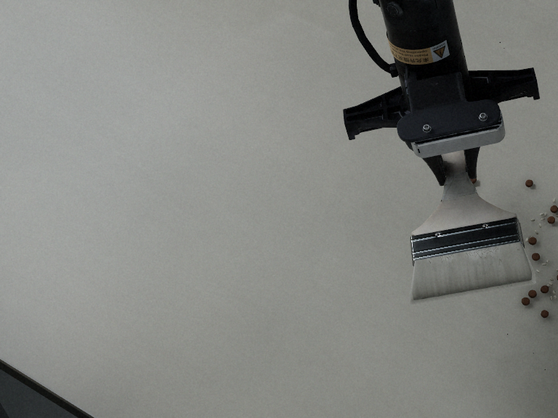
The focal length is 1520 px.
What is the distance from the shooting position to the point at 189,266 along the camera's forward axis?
143.0cm

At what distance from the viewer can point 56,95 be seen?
1541 millimetres

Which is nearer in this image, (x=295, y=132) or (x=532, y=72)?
(x=532, y=72)

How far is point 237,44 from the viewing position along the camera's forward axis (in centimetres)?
155.5

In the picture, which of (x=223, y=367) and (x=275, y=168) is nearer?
(x=223, y=367)

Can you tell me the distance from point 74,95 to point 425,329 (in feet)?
1.436

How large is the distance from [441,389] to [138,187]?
35.8cm

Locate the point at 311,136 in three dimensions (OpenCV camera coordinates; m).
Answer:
(0.032, -0.071, 1.492)

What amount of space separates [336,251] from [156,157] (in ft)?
0.679

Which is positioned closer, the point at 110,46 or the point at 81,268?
the point at 81,268

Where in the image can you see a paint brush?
(474, 262)

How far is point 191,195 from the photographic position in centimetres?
146.9

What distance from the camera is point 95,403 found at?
53.83 inches

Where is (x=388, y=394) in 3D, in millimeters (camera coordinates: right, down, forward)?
(97, 165, 1350)

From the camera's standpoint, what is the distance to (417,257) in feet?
4.176

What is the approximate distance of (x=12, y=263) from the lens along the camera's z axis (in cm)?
144.6

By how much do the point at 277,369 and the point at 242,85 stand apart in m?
0.314

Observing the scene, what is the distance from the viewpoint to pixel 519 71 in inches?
50.49
